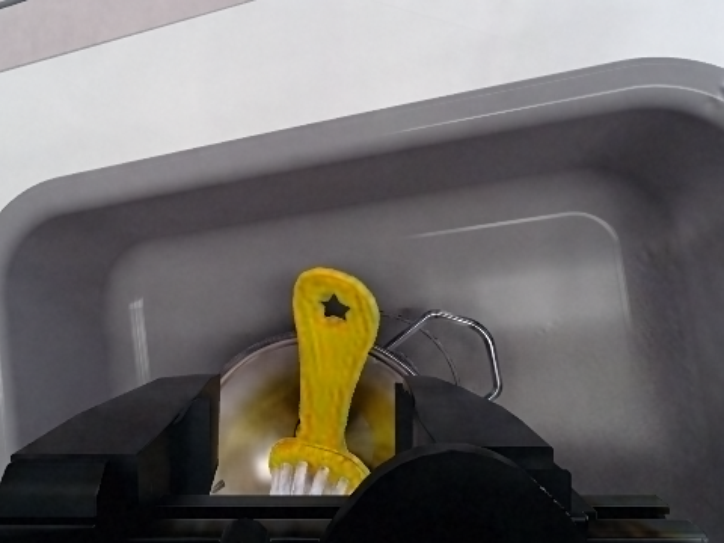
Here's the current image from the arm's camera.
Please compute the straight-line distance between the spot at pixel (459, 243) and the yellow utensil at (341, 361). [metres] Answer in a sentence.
Measured point to point, the spot at pixel (459, 243) and the yellow utensil at (341, 361) are 0.065m apart.
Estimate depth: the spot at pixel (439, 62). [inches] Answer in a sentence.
Measured from the camera, the spot at pixel (439, 62) is 5.9in away.
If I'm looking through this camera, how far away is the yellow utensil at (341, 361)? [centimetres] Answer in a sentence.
The distance between the lens and the yellow utensil at (341, 361) is 17.2cm.
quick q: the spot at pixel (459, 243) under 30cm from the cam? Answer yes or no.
yes
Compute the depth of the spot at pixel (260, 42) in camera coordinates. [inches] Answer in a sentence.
The estimated depth of the spot at pixel (260, 42) from the camera is 6.2in.
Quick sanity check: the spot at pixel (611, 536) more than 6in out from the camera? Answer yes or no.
no
